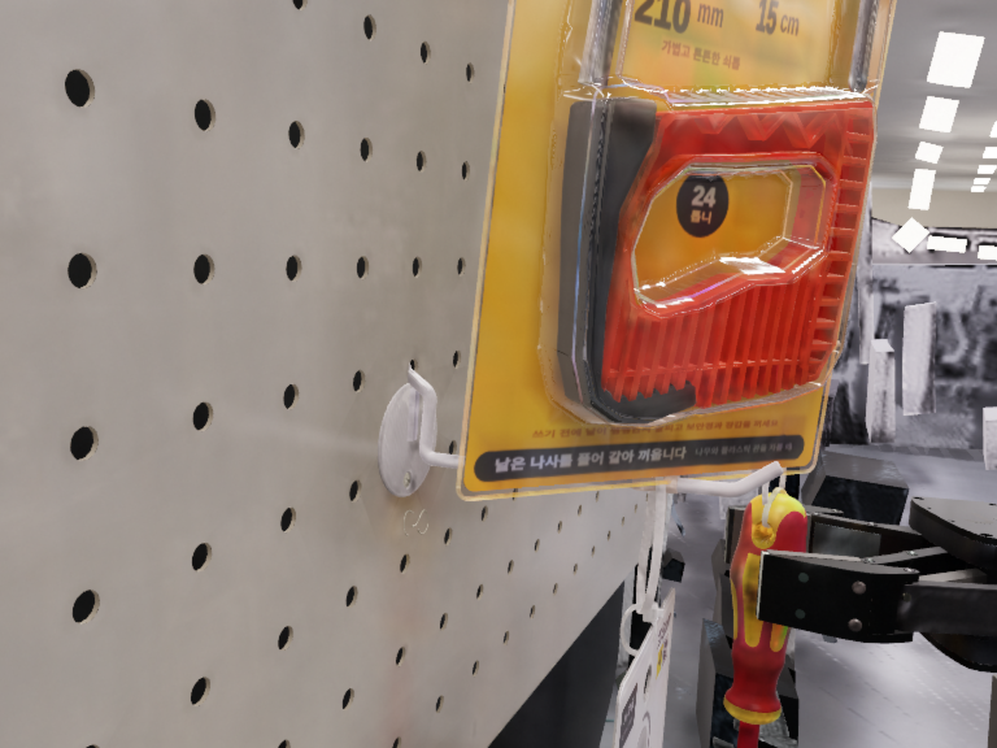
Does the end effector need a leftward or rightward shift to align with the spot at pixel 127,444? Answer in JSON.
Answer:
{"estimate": "left"}
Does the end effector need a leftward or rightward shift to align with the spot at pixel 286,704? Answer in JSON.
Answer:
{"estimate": "left"}
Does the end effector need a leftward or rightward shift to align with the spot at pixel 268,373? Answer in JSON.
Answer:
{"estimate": "left"}
